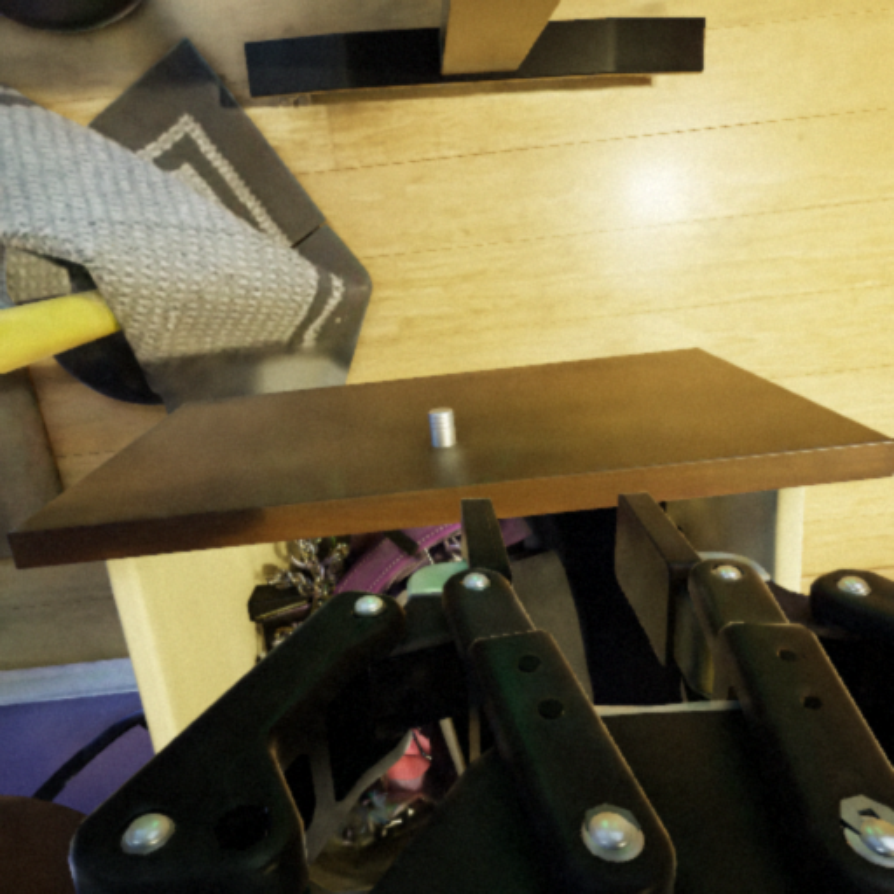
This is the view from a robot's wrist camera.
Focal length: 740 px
Query: Please state the horizontal and vertical adjustment that aligns the gripper's axis with the point at 591,561. Use a full sentence.
Result: To aim the arm at the point at 591,561, jog it 2.6 inches right and 5.1 inches down.
Query: Give the along-axis distance from the fingertip plane to the point at 591,561. Use a full sentence.
Result: The approach depth from the fingertips to the point at 591,561 is about 9.2 inches.
Query: To grab the point at 233,641, do I steer left or right? Use a full sentence.
Result: To reach the point at 233,641, the hand has to go left.
Query: According to the camera on the gripper, do we move up or down to point at the point at 233,641? Use a full sentence.
Result: In the wrist camera frame, the gripper points at the point at 233,641 by going down.
Query: Fingertips to the point at 484,442, what's the distance? Tell me briefly.
Result: The point at 484,442 sits 6.7 inches from the gripper's fingertips.
